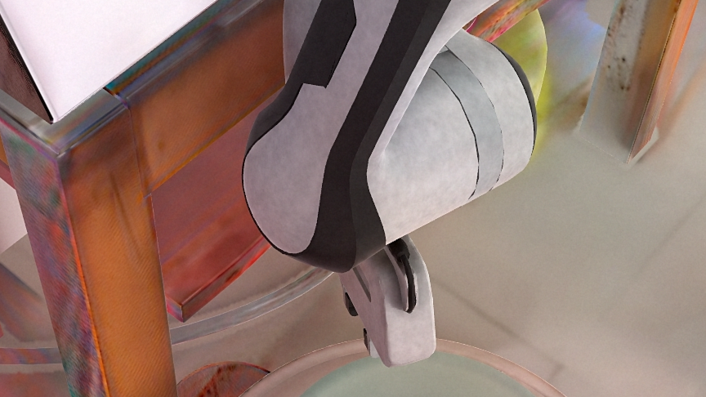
What's the distance between the spot at pixel <310, 11> and the spot at pixel <341, 28>? I need it in cm.
Answer: 15 cm
I'm trying to figure out if the spot at pixel <504, 368> or the spot at pixel <341, 28> is closer to the camera. Which?
Answer: the spot at pixel <341, 28>
Say whether the spot at pixel <538, 65> sits closer to the lens than the spot at pixel <442, 122> does. Reply YES or NO.
Answer: NO
